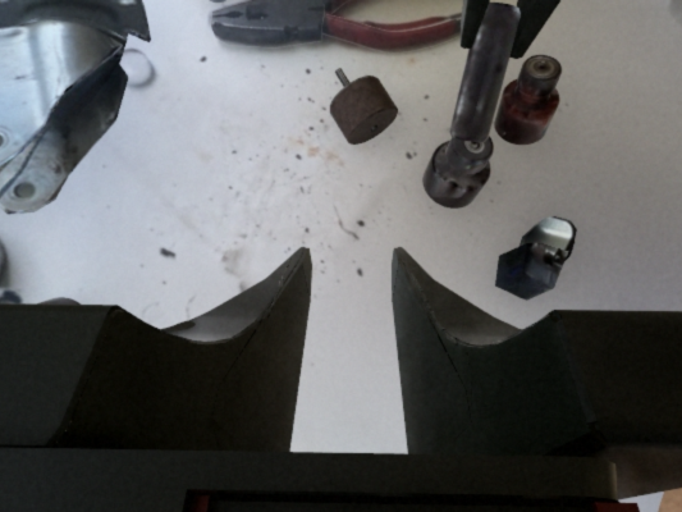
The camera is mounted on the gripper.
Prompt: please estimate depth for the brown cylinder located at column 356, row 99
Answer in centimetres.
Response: 26cm.

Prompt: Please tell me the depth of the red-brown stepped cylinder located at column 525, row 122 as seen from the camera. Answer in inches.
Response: 11in.

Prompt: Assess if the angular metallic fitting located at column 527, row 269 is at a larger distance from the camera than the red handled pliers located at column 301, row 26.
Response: No.

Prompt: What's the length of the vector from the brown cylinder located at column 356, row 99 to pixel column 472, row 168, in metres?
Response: 0.08m.

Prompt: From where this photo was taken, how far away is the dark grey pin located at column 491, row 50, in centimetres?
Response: 12cm.

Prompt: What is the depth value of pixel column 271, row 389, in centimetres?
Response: 10cm.

